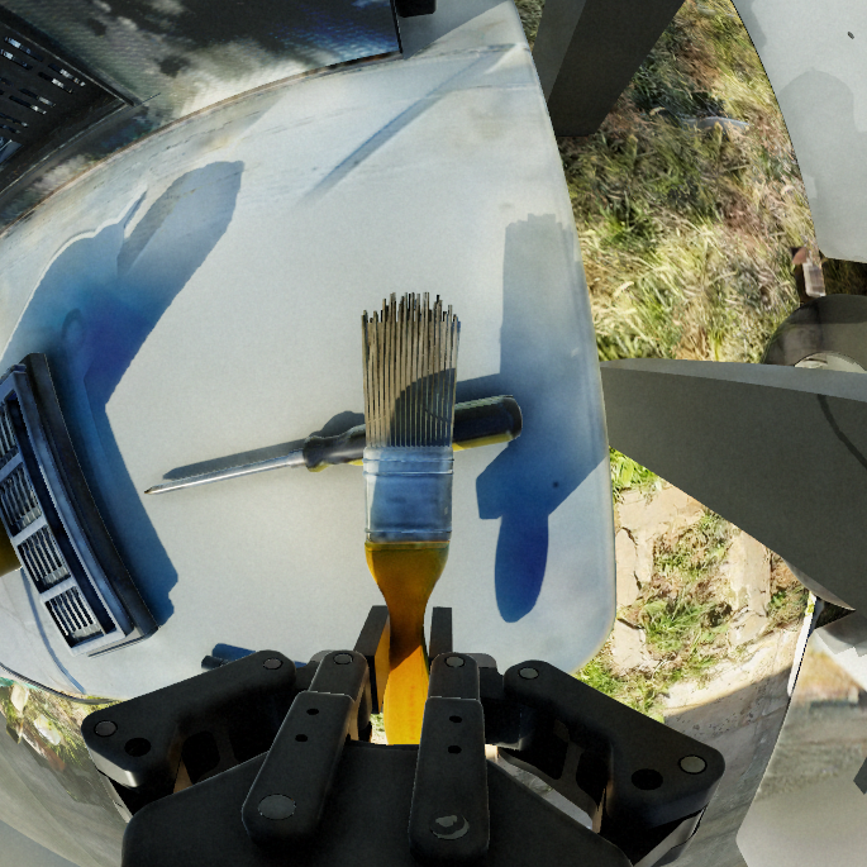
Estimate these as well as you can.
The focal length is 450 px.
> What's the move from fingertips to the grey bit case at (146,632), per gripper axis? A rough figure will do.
Looks like 15 cm left, 3 cm down and 4 cm forward.
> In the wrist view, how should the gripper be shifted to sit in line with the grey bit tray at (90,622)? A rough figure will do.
About 18 cm left and 3 cm down.
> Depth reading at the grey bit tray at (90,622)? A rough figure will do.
Around 17 cm.
